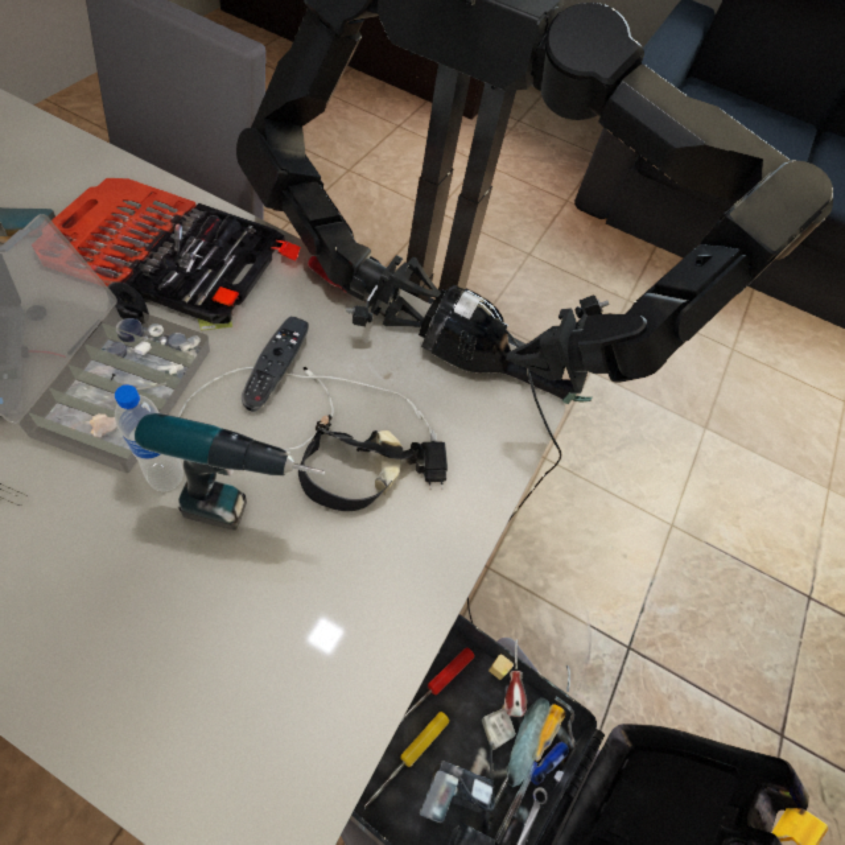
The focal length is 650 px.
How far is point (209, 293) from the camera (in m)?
1.17
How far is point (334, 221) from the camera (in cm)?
120.2
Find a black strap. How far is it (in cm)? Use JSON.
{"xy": [390, 458], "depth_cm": 101.5}
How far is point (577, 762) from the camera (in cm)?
109.6
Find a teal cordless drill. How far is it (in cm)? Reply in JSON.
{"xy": [200, 453], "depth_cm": 78.8}
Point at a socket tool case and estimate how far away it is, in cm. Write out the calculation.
Position in the image: (124, 234)
Endpoints: (61, 211), (257, 281)
Span in pixels = sqrt((257 - 61)^2 + (281 - 211)^2) = 208 px
Physical span: about 40.6 cm
Distance from the camera = focal length * physical span / span in pixels = 650 * 40.6 / 208 = 126.9 cm
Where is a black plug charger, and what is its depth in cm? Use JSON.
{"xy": [439, 464], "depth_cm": 104.2}
